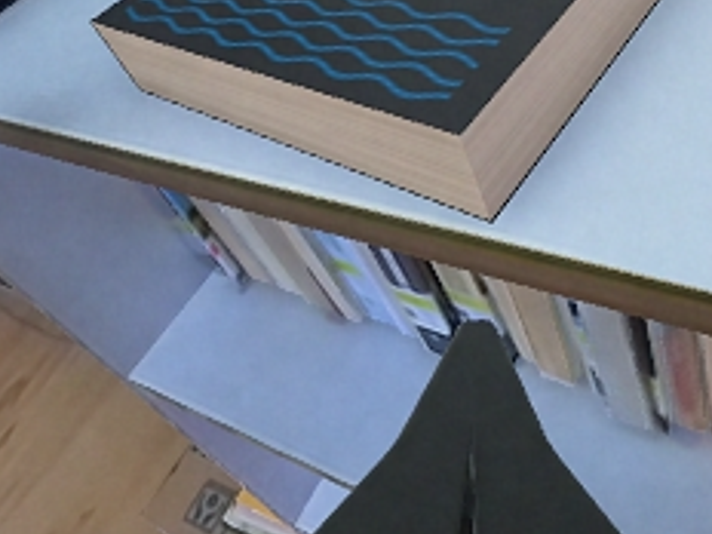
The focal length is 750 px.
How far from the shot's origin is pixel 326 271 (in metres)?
0.486

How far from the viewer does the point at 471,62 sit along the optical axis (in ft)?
0.489

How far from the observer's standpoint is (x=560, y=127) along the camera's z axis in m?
0.165

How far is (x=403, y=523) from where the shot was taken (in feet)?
0.213

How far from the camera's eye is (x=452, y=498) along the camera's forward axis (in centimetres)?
6.7

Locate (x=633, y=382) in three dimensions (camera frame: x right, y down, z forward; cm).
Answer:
(14.2, 5.6, 37.0)

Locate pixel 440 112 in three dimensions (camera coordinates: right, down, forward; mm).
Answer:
(17, -31, 143)

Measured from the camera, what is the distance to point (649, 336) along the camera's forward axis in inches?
12.89

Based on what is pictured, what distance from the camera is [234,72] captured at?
0.184 metres

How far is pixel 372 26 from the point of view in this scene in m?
0.170

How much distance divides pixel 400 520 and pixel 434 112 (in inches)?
3.72
